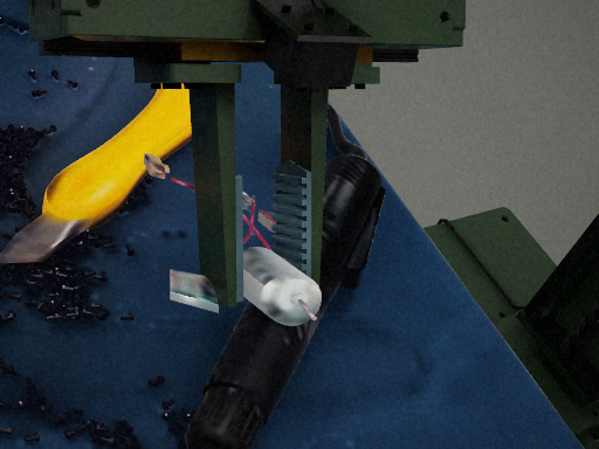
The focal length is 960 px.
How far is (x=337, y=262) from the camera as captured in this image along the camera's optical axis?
458 millimetres

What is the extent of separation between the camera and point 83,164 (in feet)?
1.544

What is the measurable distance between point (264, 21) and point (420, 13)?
64 mm

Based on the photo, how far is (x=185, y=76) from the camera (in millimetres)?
312

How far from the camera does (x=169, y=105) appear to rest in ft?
1.705

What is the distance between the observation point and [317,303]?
33.7 centimetres

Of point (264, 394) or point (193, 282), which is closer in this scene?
point (193, 282)

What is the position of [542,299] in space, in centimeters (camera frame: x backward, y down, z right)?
(-114.7, 9.1, 29.2)

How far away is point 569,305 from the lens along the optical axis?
116.2cm

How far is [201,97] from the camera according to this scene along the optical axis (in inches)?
13.24

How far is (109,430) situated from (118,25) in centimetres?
17.7

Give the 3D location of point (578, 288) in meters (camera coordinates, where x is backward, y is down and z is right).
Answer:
(-1.144, 0.076, 0.334)

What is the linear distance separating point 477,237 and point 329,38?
1063 millimetres

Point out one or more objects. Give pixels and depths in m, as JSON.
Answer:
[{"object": "scattered black screws", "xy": [47, 309], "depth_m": 0.420}, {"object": "silver motor", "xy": [297, 308], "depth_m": 0.336}]

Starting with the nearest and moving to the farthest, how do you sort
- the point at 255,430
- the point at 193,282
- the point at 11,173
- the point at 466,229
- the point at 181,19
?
the point at 181,19
the point at 193,282
the point at 255,430
the point at 11,173
the point at 466,229

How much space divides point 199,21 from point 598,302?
2.870 feet

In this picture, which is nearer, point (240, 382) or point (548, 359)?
point (240, 382)

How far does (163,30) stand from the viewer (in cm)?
30.4
